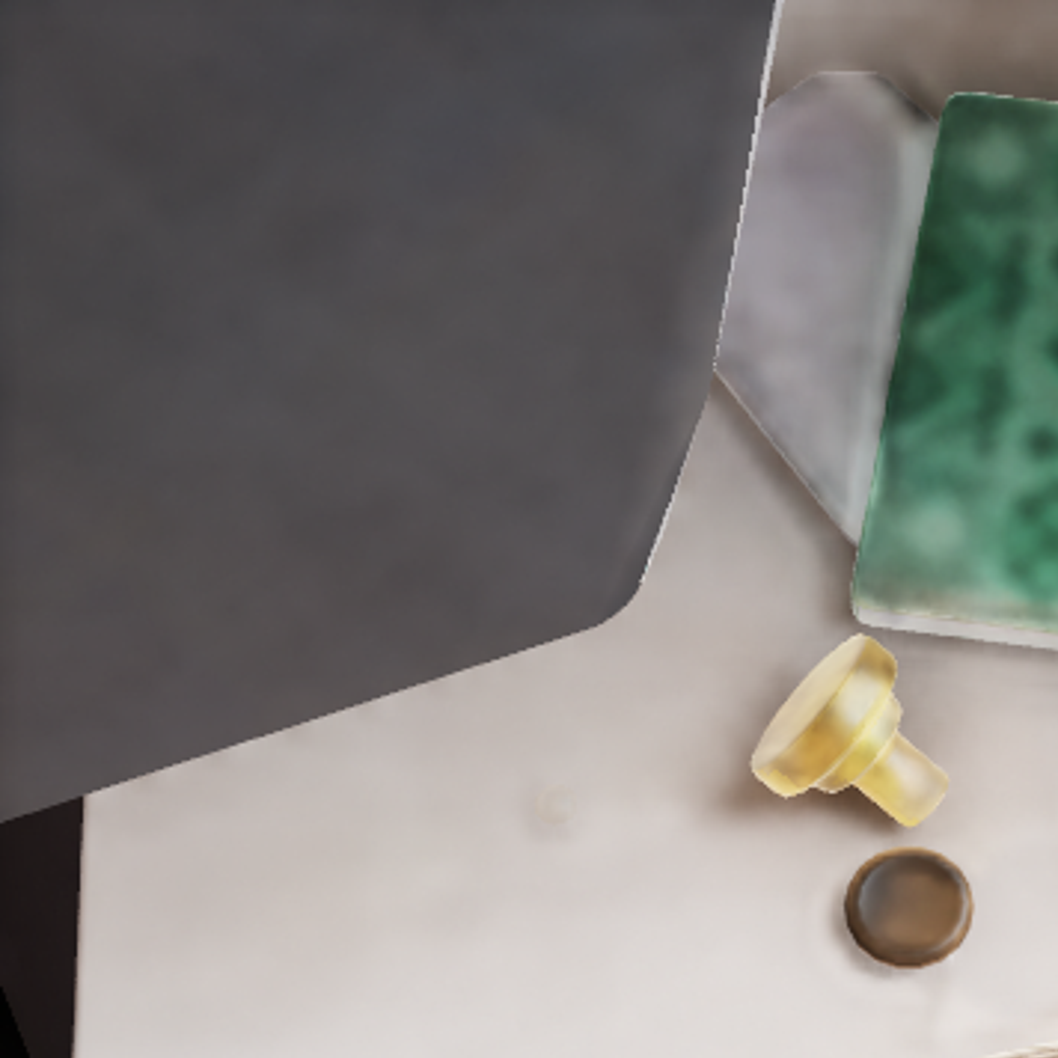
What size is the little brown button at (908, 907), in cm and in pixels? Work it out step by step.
True span ≈ 1.3 cm
Edges: (844, 907), (974, 907)
Apparent span = 974 - 844 = 130 px
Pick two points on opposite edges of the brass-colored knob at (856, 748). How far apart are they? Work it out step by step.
True span ≈ 1.9 cm
Edges: (796, 688), (925, 816)
Apparent span = √((925 - 796)² + (816 - 688)²) = 182 px
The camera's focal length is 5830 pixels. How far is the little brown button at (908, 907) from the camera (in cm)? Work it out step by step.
Depth = focal length × true span / apparent span = 5830 × 1.3 / 130 = 58.3 cm
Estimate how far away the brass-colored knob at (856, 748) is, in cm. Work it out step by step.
Depth = focal length × true span / apparent span = 5830 × 1.9 / 182 = 60.9 cm
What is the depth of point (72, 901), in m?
1.333
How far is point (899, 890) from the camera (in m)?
0.569
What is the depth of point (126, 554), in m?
0.282
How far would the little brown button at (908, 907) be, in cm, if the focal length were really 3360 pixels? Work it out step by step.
Depth = focal length × true span / apparent span = 3360 × 1.3 / 130 = 33.6 cm
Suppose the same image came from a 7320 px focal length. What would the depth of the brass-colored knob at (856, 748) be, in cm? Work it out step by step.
Depth = focal length × true span / apparent span = 7320 × 1.9 / 182 = 76.4 cm
